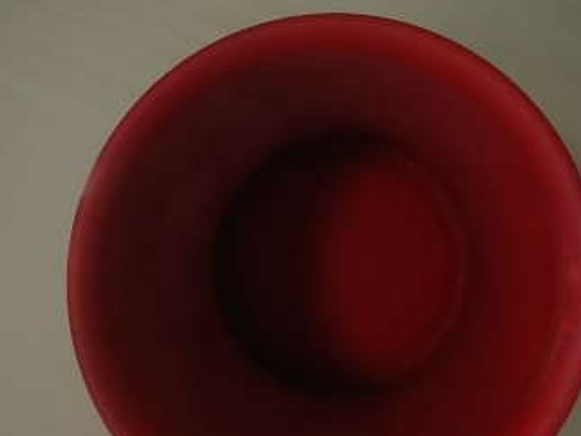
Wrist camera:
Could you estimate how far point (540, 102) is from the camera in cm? By my estimate, point (540, 102) is 16.7 centimetres from the camera.
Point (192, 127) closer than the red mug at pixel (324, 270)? Yes
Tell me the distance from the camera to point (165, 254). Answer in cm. Looking through the camera, point (165, 254) is about 13.2 centimetres away.
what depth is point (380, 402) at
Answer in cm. The camera is separated from point (380, 402) by 15.4 centimetres.
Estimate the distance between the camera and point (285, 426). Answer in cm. The photo places point (285, 426) at a depth of 13.4 centimetres.
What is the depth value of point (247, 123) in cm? The z-distance from the camera to point (247, 123) is 13.3 centimetres.
